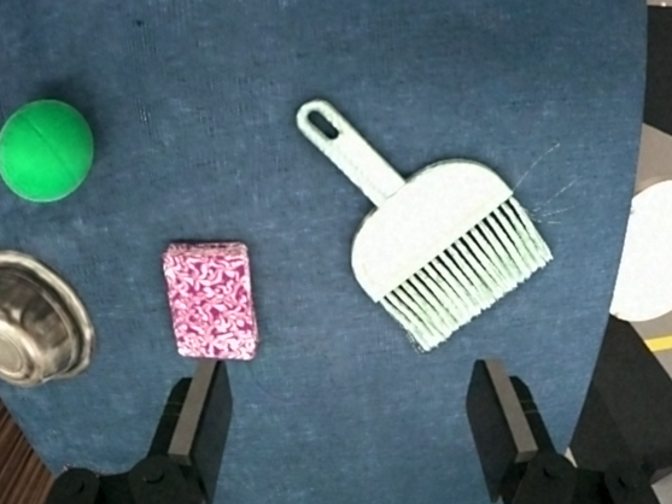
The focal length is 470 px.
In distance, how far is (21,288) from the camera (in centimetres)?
31.4

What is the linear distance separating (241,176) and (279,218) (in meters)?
0.04

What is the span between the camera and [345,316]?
34.7 cm

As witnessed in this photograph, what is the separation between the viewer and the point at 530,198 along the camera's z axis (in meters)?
0.30

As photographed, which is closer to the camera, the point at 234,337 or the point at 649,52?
the point at 234,337

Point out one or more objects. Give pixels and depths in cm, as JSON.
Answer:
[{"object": "green ball", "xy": [54, 158], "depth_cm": 23.3}, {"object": "light green hand brush", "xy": [413, 228], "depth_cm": 30.3}]

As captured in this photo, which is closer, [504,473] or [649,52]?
[504,473]

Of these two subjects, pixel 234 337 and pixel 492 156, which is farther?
pixel 234 337

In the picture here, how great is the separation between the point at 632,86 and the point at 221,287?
0.32 m

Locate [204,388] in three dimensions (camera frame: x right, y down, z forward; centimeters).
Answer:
(-3.4, 3.6, 11.7)

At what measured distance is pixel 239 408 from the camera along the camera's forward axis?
15.51 inches

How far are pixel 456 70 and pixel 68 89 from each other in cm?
24.9

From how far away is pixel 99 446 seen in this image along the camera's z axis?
16.95 inches

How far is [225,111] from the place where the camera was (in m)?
0.28

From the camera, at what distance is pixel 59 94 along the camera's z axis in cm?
26.8

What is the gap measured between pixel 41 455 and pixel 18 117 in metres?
0.42

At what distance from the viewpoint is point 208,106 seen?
0.28 m

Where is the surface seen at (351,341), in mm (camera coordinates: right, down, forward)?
(12, 69, 358)
